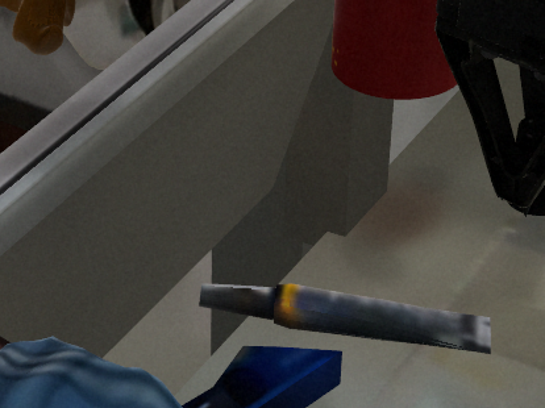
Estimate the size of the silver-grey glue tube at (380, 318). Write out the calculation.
Actual span ~ 8.9 cm
Endpoints: (227, 297), (491, 334)
Span in the image = sqrt((491 - 227)**2 + (334 - 297)**2) = 267 px
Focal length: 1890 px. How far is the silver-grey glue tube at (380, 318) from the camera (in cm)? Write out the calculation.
Distance from the camera = focal length * actual span / span in the image = 1890 * 8.9 / 267 = 63.0 cm
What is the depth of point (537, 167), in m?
0.67
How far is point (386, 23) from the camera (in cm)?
75.9
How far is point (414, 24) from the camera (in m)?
0.76
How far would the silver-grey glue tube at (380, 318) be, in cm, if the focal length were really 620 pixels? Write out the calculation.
Distance from the camera = focal length * actual span / span in the image = 620 * 8.9 / 267 = 20.7 cm
